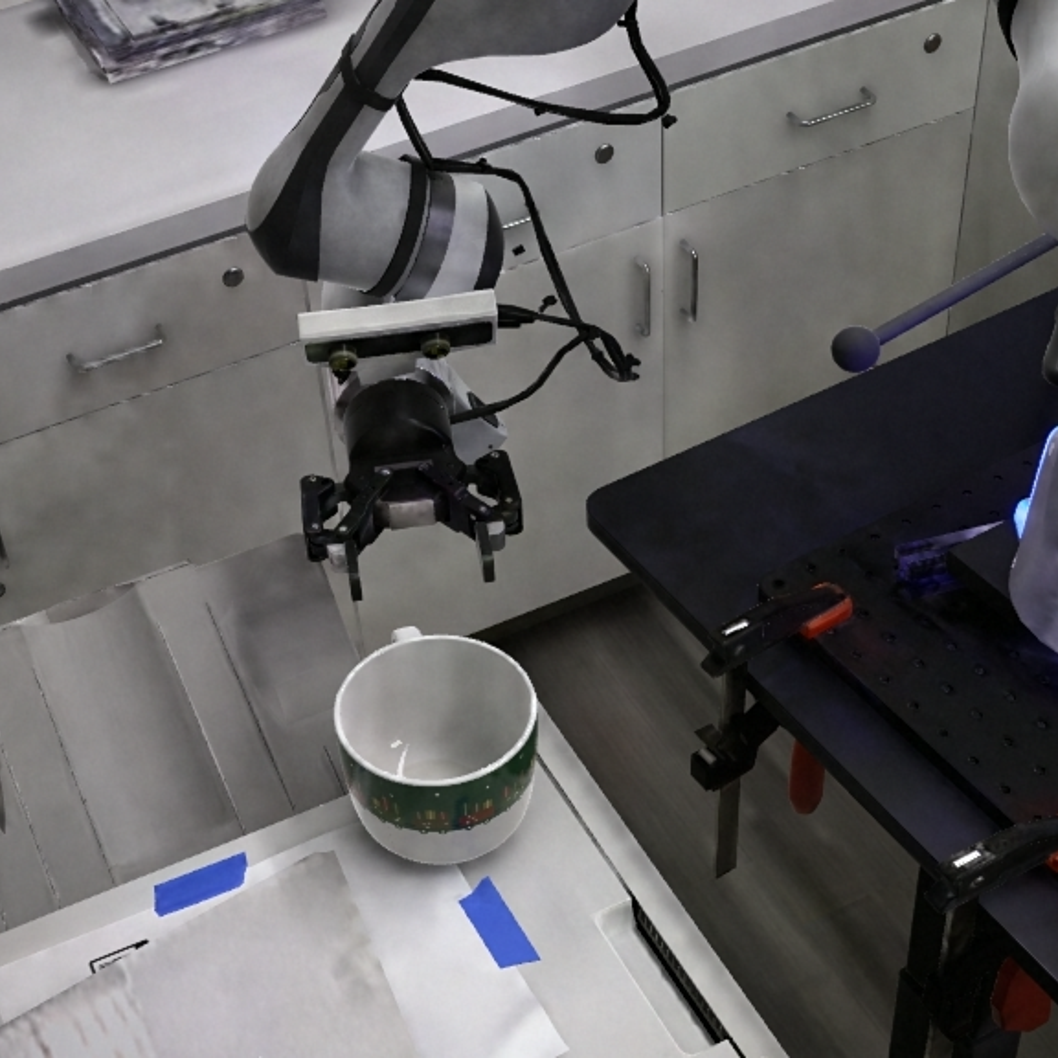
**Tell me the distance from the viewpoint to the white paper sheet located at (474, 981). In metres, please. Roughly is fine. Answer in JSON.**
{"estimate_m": 1.1}

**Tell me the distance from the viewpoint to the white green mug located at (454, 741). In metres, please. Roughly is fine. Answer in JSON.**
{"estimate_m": 1.2}

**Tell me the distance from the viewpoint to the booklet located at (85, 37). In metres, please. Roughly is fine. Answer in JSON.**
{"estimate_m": 2.2}

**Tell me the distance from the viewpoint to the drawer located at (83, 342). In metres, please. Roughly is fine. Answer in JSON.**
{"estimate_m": 2.0}

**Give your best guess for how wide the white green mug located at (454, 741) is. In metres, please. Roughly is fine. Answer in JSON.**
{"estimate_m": 0.1}

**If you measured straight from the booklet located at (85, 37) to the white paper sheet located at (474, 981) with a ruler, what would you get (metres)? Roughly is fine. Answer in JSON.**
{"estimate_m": 1.5}

